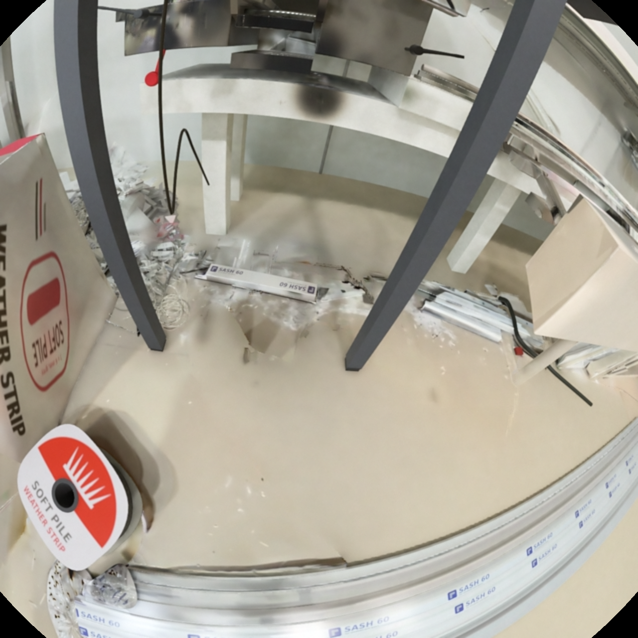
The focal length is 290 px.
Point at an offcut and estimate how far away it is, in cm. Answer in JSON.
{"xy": [236, 273], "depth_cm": 87.3}
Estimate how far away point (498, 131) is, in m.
0.260
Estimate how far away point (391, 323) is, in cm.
59.9
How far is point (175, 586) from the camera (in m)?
0.361
